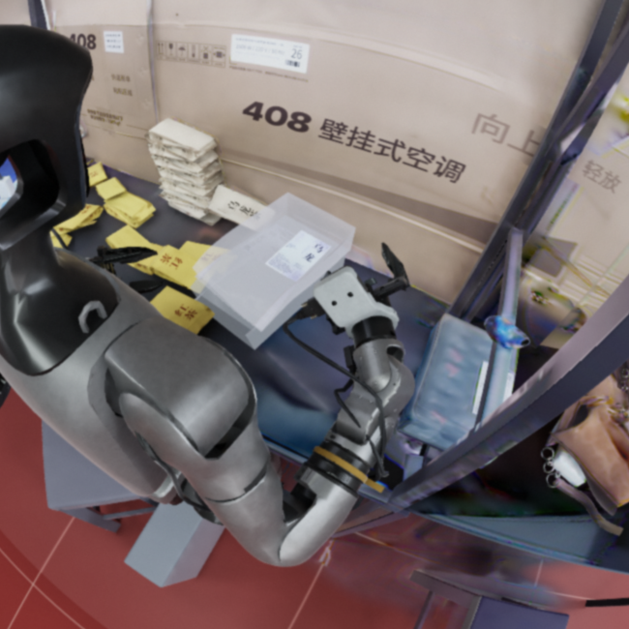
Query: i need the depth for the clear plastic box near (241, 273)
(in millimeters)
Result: 549
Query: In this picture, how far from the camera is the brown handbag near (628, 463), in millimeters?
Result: 422
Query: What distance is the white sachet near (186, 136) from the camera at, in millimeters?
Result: 642
